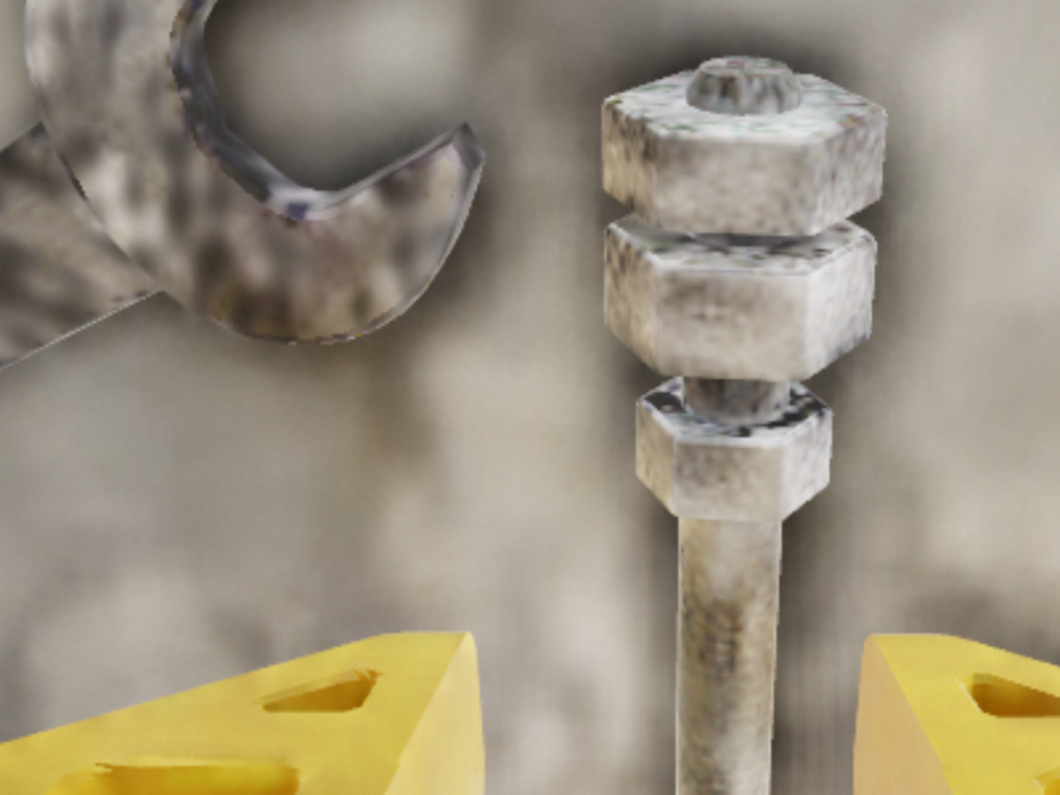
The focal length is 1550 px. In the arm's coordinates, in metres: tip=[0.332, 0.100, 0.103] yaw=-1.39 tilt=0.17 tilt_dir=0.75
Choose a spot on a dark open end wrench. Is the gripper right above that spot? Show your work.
Dark open end wrench: at (62, 215)
Where the gripper would land: (673, 626)
Gap right in the image ≈ -0.035 m
Gap up in the image ≈ 0.029 m
Image right, in the arm's axes = (cos(yaw), sin(yaw)) = (cos(-1.39), sin(-1.39)) = (0.180, -0.984)
Image up, in the arm's axes = (-sin(yaw), cos(yaw)) = (0.984, 0.180)
Move = gap right × image right + gap up × image up = -0.035 × (0.180, -0.984) + 0.029 × (0.984, 0.180) = (0.022, 0.040) m
Goal = tip + move = (0.332, 0.100) + (0.022, 0.040) = (0.354, 0.140) m
Distance to move = √(0.022² + 0.040²) = 0.046 m
Lined up (within 0.02 m)? 0.046 ≥ 0.02, so no
